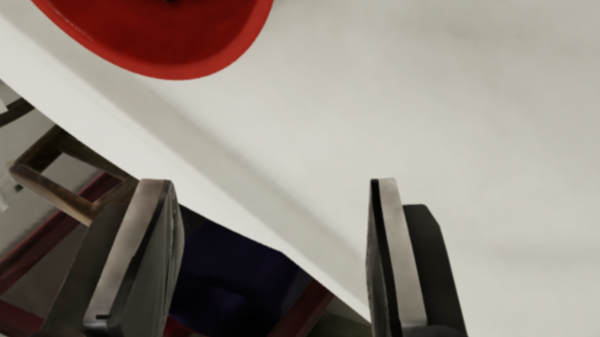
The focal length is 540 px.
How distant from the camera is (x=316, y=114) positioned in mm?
300

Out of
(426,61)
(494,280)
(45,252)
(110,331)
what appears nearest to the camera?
(110,331)

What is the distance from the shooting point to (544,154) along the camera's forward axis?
24.8 centimetres

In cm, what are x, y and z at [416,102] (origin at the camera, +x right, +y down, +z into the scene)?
(5.7, -3.3, 26.4)

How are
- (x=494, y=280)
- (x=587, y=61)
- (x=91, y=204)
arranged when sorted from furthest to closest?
1. (x=91, y=204)
2. (x=494, y=280)
3. (x=587, y=61)

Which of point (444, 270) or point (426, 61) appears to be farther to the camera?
point (426, 61)

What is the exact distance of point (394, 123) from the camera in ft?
0.914

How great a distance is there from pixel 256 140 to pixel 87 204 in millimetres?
555

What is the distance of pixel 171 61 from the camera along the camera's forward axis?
25.1cm

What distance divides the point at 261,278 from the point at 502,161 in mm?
1039

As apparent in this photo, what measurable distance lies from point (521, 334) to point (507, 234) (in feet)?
0.277

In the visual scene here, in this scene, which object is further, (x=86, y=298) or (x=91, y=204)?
(x=91, y=204)

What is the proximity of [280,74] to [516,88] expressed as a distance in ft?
0.402

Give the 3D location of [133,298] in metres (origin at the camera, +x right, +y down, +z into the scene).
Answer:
(-0.028, 0.022, 0.093)

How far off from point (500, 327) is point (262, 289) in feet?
3.042

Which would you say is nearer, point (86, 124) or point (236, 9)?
point (236, 9)

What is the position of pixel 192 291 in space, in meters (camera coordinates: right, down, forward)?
(-0.293, 0.338, 1.496)

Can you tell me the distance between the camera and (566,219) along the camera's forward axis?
0.264 metres

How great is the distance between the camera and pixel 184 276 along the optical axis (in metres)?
1.458

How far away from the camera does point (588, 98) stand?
0.223m

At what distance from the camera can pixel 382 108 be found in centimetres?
27.6

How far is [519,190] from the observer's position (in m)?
0.267

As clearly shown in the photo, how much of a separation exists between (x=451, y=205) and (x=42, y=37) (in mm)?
264
